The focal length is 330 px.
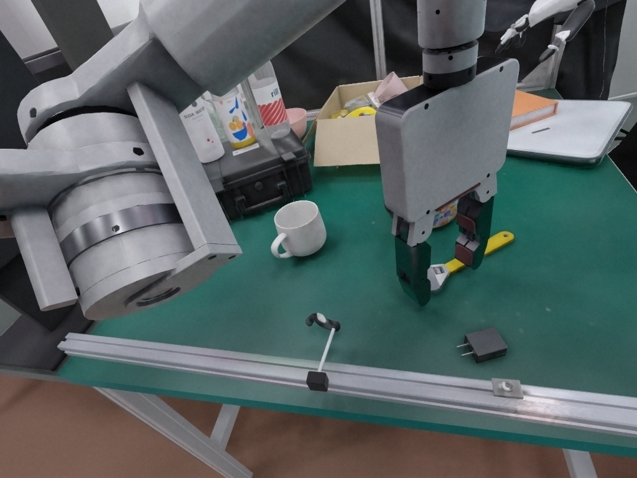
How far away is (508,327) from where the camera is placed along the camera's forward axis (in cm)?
45.5

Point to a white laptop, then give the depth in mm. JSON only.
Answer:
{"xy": [582, 129], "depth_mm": 726}

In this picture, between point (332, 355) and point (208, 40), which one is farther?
point (332, 355)

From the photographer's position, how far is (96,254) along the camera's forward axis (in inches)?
7.39

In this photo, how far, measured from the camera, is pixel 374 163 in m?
0.770

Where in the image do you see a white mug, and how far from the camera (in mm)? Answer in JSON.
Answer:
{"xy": [296, 221], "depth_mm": 687}

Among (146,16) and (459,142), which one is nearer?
(146,16)

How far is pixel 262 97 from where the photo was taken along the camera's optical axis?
747 mm

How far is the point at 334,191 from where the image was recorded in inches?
31.82

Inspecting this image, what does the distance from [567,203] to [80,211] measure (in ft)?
2.379

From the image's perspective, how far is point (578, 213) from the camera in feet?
1.898

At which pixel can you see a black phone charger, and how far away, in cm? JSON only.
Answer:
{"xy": [477, 342], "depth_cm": 42.7}

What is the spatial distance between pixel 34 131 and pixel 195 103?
55.0 cm

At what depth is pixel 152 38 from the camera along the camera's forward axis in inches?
7.76

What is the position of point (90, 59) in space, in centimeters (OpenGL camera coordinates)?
(-14.6, 11.5, -21.0)

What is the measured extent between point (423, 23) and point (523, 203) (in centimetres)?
47.8

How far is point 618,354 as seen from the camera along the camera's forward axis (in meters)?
0.399

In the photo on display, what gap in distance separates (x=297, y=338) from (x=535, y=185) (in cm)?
55.6

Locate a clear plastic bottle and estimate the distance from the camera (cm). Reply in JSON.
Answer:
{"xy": [264, 86], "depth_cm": 73.1}

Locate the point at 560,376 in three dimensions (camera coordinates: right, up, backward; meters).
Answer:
(0.291, -0.165, -0.395)

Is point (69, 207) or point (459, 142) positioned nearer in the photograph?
point (69, 207)
